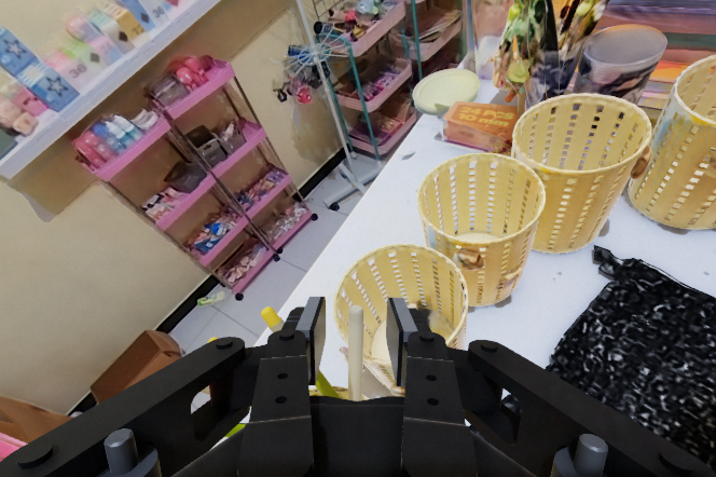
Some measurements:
Question: aligned with the long thin stick at (x=353, y=346) within 0.03 meters? Reply YES or NO.
Answer: YES

Question: Looking at the wrist camera feed, what's the up/down separation between the yellow basket at (x=568, y=213) and the gripper's pointing line?
Answer: up 0.034 meters

Question: How much should the end effector move right or left, up or down, and forward or back to get to the spot at (x=597, y=207)?
Answer: right 0.179 meters, up 0.038 meters, forward 0.118 meters

